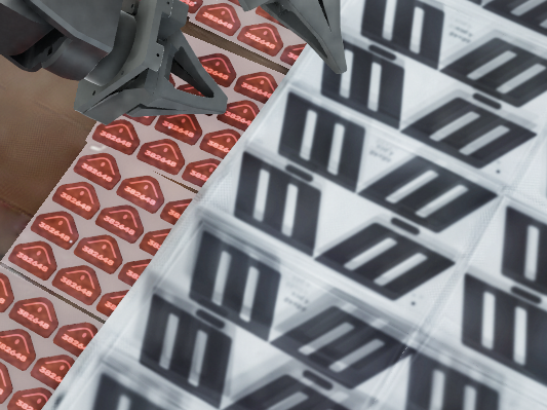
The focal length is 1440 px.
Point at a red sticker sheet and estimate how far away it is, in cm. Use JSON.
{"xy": [101, 199], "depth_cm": 110.6}
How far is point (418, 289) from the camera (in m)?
1.055
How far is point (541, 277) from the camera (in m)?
1.053
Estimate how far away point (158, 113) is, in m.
1.081
